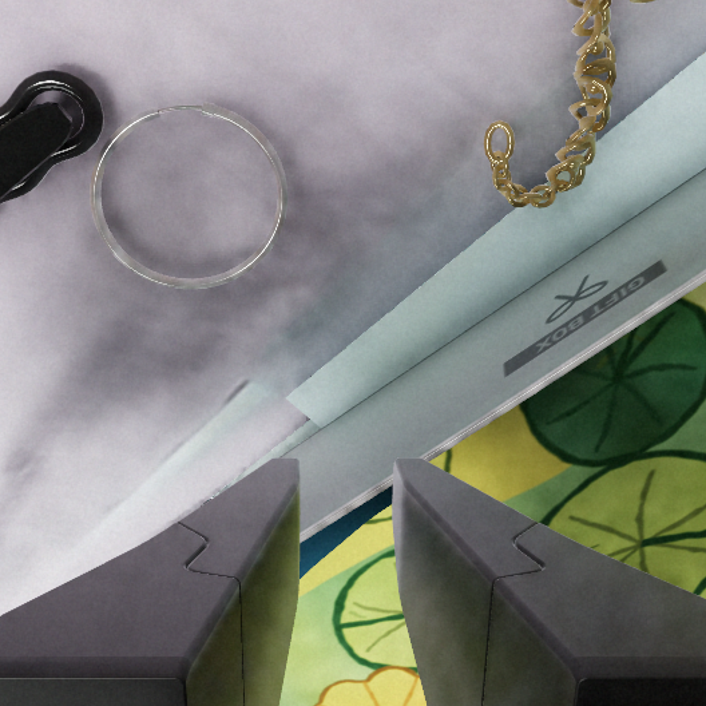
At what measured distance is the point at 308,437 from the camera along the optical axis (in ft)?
0.68

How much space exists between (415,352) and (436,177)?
35mm

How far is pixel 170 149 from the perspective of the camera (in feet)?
0.57

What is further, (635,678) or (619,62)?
(619,62)

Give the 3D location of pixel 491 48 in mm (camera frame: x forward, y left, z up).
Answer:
(170, -23, 50)

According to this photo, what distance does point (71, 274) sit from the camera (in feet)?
0.60

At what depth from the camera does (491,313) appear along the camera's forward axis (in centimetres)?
19.4

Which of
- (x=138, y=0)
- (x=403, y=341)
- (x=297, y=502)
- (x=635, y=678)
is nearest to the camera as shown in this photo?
(x=635, y=678)

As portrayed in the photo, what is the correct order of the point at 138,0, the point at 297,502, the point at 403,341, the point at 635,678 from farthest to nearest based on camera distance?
1. the point at 403,341
2. the point at 138,0
3. the point at 297,502
4. the point at 635,678

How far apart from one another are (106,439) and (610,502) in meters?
0.10

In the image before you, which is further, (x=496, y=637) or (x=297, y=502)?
(x=297, y=502)

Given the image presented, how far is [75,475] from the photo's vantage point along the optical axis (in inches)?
8.37

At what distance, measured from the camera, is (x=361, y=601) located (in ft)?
0.76

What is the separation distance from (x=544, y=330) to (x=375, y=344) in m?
0.04

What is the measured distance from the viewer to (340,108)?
6.86 inches

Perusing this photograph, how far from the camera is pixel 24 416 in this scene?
0.19 meters

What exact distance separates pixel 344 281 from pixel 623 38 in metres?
0.06

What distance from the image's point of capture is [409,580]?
0.13 m

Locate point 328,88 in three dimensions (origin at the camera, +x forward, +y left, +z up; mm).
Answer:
(171, 4, 43)

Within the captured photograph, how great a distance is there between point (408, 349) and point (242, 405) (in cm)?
3.7

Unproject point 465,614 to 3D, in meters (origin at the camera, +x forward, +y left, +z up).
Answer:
(0.107, -0.011, -0.026)

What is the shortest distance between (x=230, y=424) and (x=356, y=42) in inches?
3.37
